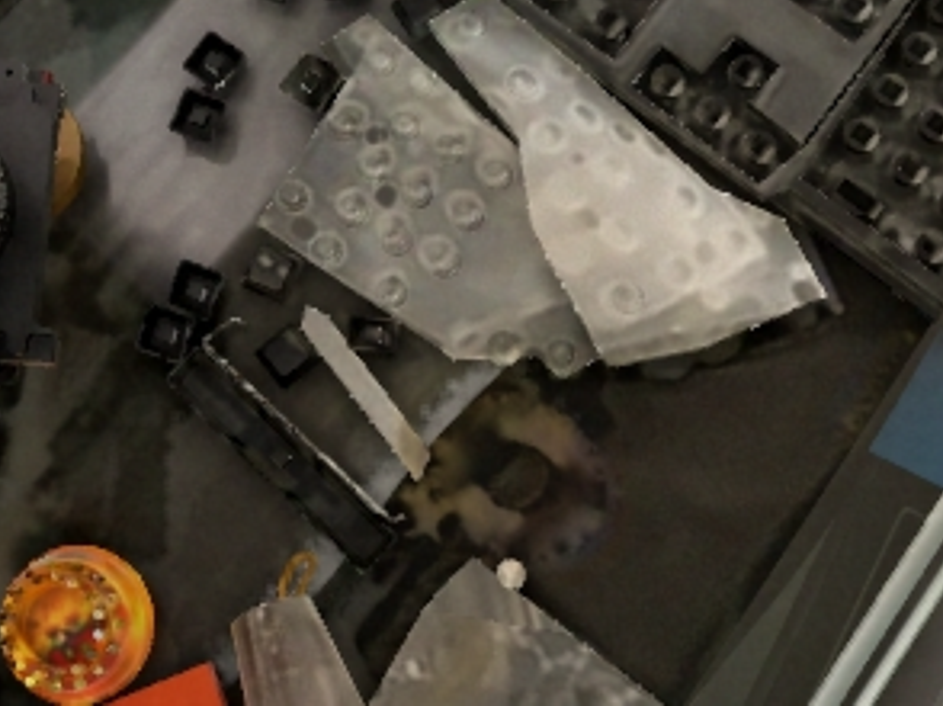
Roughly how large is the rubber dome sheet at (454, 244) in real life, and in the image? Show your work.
True span ≈ 12.8 cm
Edges: (320, 125), (589, 364)
Span in pixels = √((589 − 320)² + (364 − 125)²) = 360 px
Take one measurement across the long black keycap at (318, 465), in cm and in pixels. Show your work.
True span ≈ 9.5 cm
Edges: (200, 347), (395, 542)
Span in pixels = √((395 − 200)² + (542 − 347)²) = 276 px
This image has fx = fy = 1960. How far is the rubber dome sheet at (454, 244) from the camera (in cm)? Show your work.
Depth = focal length × true span ÷ span in pixels = 1960 × 12.8 ÷ 360 = 69.7 cm
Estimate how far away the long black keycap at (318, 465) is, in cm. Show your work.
Depth = focal length × true span ÷ span in pixels = 1960 × 9.5 ÷ 276 = 67.5 cm
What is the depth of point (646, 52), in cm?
70.1
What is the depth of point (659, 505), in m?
0.673
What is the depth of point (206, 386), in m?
0.696
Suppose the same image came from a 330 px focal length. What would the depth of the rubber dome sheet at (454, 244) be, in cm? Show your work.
Depth = focal length × true span ÷ span in pixels = 330 × 12.8 ÷ 360 = 11.7 cm
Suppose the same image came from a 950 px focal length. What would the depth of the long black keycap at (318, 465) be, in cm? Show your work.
Depth = focal length × true span ÷ span in pixels = 950 × 9.5 ÷ 276 = 32.7 cm
